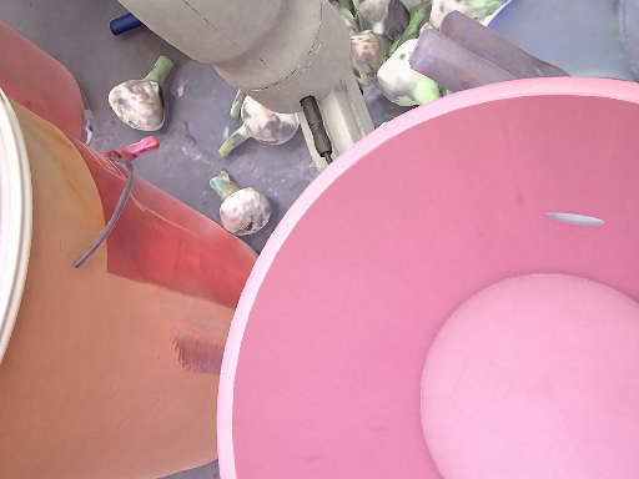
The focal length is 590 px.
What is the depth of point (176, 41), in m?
0.343
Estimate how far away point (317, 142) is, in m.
0.405
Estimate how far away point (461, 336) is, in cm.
51.9
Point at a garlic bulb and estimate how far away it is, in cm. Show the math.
Pixel: (127, 99)
Opposite edges: (114, 87), (163, 95)
Size in the image = sqrt((163 - 114)^2 + (95 - 87)^2) = 50 px
True size ≈ 5.5 cm
Depth = focal length * true size / size in the image = 590 * 5.5 / 50 = 64.9 cm
